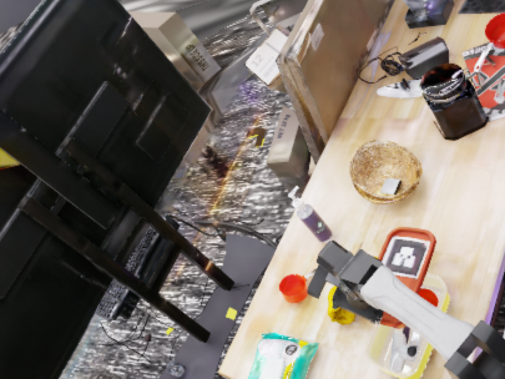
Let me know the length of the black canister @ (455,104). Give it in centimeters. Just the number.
21
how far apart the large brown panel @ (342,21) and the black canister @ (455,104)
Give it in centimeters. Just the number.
48
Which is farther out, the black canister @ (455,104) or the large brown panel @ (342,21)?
large brown panel
